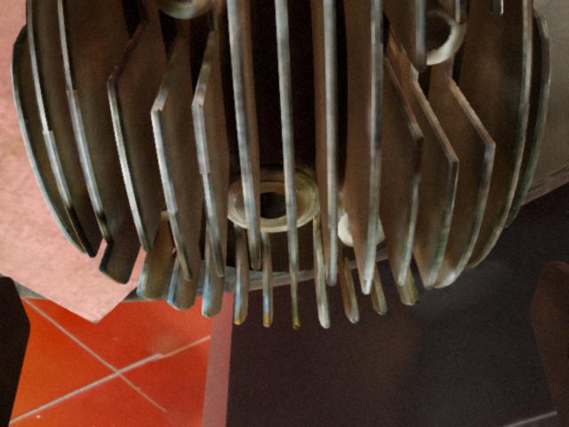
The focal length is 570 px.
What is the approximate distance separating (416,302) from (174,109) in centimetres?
8.5

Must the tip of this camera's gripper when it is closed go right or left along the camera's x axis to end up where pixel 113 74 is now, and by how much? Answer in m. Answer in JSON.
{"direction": "left", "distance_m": 0.032}

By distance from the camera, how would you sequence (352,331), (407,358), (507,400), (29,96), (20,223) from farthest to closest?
1. (352,331)
2. (407,358)
3. (507,400)
4. (20,223)
5. (29,96)

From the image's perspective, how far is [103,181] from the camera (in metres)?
0.126

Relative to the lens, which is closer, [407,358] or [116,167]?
[116,167]

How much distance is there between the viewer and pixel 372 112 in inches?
4.25

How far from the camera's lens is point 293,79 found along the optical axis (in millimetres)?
141

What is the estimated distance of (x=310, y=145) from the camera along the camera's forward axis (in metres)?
0.151

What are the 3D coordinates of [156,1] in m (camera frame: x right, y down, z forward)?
(-0.030, -0.050, 0.135)

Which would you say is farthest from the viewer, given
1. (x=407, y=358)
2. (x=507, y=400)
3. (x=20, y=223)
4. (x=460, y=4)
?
(x=407, y=358)

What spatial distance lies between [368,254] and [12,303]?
0.072 metres

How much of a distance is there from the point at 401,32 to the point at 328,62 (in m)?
0.024

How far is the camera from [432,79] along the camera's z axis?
0.526ft

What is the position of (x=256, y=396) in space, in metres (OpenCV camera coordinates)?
(-0.016, 0.107, 0.334)

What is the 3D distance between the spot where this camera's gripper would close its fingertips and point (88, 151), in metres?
0.049

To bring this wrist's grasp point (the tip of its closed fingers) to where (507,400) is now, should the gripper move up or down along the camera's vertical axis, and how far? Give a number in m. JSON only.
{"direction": "down", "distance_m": 0.070}

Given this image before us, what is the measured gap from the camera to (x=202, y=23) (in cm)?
14.5

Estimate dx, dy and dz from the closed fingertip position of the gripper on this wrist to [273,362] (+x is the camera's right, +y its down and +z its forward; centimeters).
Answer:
(-0.6, 7.5, 23.6)

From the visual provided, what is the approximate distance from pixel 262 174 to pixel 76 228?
0.051 meters

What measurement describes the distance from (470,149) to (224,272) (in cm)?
6.3

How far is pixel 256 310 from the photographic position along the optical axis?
1.281 feet

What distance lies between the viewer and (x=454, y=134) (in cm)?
14.2

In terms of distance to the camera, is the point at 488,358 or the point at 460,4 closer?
the point at 460,4

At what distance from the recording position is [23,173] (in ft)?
0.617

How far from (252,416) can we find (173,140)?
0.795 feet

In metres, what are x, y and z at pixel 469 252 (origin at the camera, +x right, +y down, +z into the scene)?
(0.045, 0.009, 0.139)

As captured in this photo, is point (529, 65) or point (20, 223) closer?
point (529, 65)
